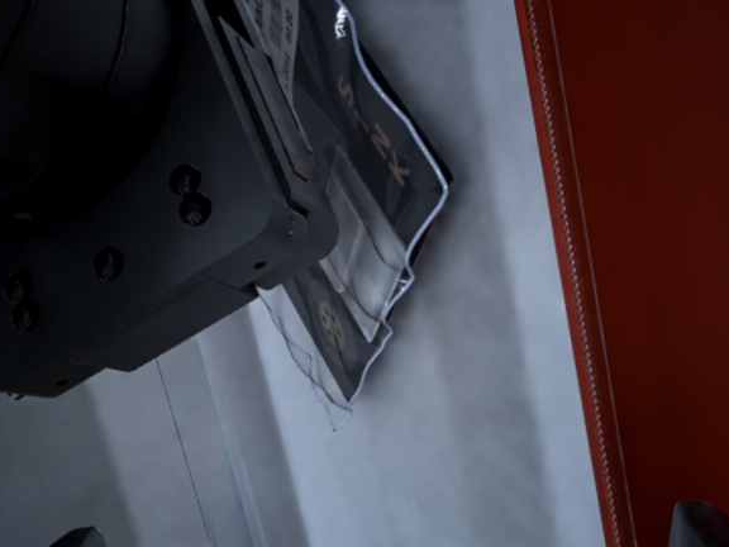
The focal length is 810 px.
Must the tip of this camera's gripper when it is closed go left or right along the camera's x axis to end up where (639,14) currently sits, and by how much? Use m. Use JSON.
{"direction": "right", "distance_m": 0.039}

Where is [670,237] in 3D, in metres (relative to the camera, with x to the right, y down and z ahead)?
(0.049, -0.006, 0.127)

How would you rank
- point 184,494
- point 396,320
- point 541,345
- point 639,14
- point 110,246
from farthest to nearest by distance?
point 184,494 > point 396,320 > point 541,345 > point 110,246 > point 639,14

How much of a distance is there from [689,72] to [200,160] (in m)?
0.081

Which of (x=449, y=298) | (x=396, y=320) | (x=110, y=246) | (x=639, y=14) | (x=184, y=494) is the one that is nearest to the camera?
(x=639, y=14)

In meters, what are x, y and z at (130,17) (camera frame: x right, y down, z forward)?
(-0.039, -0.043, 0.136)

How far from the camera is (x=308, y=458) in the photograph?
40.5 cm

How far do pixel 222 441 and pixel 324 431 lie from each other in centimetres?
29.6

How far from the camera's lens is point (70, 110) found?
129 mm

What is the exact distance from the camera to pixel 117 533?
612 millimetres

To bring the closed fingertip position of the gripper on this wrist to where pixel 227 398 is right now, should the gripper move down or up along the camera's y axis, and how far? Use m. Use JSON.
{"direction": "down", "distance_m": 0.053}

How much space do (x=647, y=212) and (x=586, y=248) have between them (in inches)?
0.58

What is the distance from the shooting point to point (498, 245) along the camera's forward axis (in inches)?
7.19

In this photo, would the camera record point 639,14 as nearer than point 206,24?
Yes

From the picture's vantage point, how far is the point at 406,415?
265mm

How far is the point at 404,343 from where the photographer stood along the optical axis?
0.818 ft

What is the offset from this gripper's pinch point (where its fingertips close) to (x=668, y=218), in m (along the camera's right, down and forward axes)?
(0.046, -0.043, 0.030)

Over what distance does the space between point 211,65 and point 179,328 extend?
4.8 cm

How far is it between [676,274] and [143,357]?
9.7 centimetres

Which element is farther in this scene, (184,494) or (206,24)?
(184,494)

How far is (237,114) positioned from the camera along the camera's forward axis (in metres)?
0.139

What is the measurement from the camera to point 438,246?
0.689 feet

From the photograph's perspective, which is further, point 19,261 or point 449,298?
point 449,298

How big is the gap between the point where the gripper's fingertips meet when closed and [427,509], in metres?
0.183

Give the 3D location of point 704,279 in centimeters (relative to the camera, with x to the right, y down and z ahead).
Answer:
(5.6, 0.1, 13.1)

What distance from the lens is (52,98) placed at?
0.410 ft

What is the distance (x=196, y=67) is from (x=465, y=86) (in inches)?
2.39
